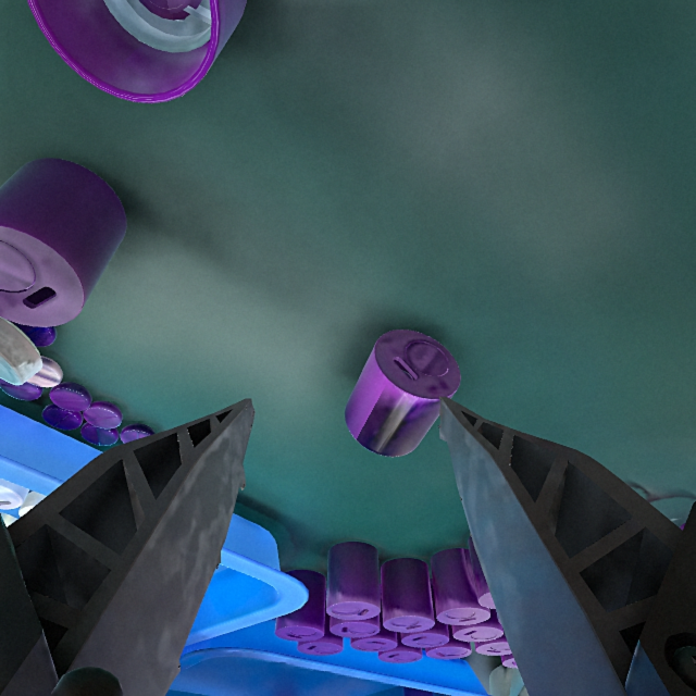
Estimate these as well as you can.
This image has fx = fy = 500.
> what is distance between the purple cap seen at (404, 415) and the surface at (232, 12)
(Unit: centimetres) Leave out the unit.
10.3
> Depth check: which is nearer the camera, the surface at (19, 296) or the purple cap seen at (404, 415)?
surface at (19, 296)
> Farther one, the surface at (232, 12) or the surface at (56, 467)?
surface at (56, 467)
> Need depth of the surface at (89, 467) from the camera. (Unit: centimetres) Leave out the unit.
7.7
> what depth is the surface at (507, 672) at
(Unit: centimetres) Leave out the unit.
42.2
